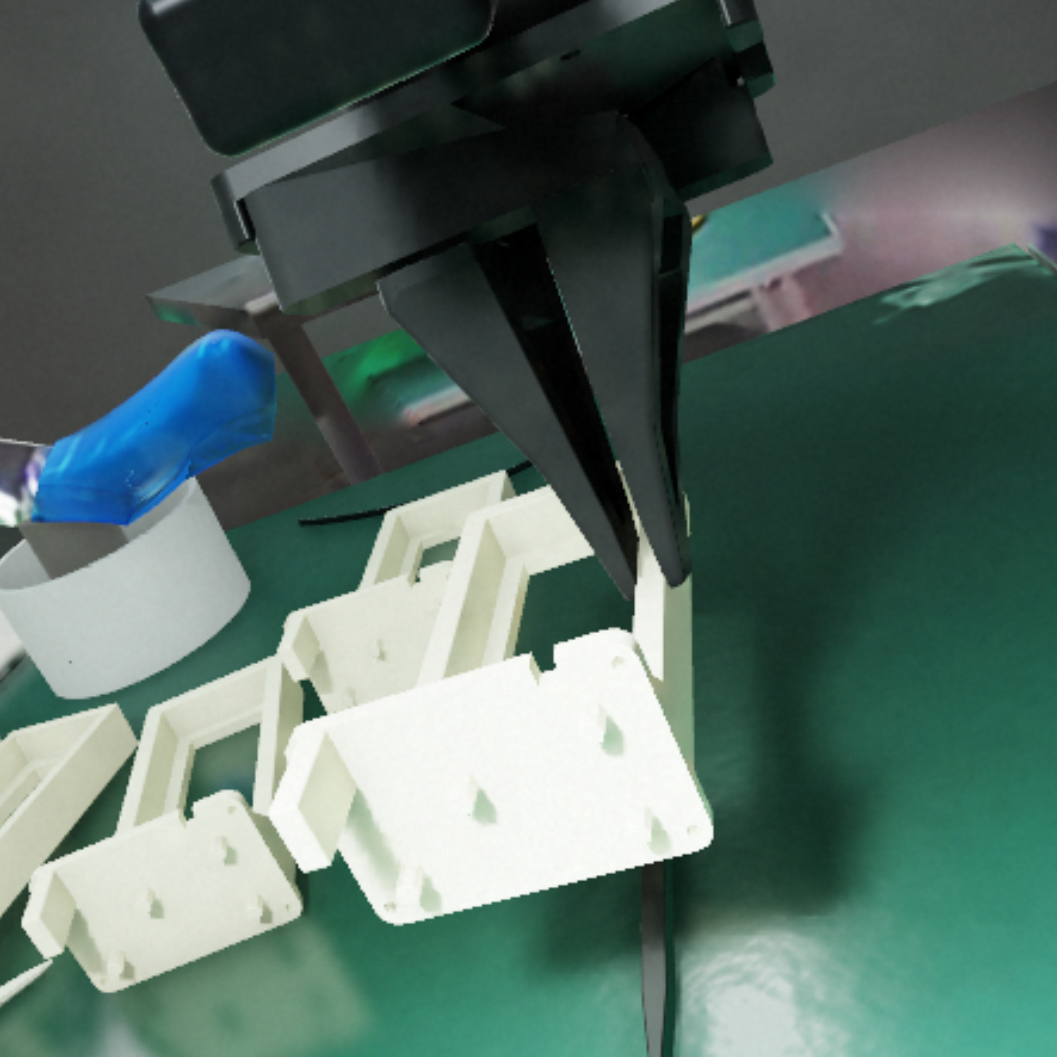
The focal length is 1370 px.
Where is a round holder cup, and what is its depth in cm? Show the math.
Pixel: (146, 592)
Edge pixels: (21, 640), (226, 538)
Span in pixels = sqrt((226 - 21)^2 + (640 - 538)^2) = 229 px
True span ≈ 9.2 cm
Depth = focal length * true span / span in pixels = 1370 * 9.2 / 229 = 55.0 cm
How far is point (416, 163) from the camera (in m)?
0.244
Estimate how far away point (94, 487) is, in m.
0.507
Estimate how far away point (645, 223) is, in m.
0.234
